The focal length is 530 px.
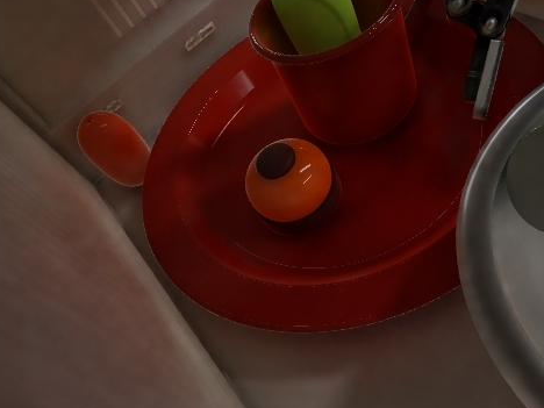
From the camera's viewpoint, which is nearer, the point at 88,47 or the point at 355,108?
the point at 355,108

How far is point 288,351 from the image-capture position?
277mm

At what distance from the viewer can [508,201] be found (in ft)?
0.689

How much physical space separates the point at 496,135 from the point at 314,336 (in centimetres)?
13.5

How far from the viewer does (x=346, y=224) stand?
303 mm

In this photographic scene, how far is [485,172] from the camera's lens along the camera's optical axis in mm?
206

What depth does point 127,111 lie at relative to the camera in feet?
1.326

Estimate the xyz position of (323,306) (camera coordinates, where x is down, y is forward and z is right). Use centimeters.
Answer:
(5.0, 25.7, 2.5)

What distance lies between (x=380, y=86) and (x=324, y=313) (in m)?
0.130

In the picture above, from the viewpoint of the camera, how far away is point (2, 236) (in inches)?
6.26

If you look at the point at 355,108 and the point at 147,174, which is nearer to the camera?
the point at 355,108

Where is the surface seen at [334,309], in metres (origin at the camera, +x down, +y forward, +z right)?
(0.051, 0.254, 0.030)

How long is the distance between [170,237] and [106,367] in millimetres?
176

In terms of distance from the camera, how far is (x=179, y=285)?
0.298 metres

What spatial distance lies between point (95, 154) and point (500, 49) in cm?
25.6

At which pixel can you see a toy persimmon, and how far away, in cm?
(287, 186), 28.6 cm

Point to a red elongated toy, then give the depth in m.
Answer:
(93, 134), 0.352 m

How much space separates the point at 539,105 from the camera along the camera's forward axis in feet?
0.701

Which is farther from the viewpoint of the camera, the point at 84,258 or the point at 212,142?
the point at 212,142
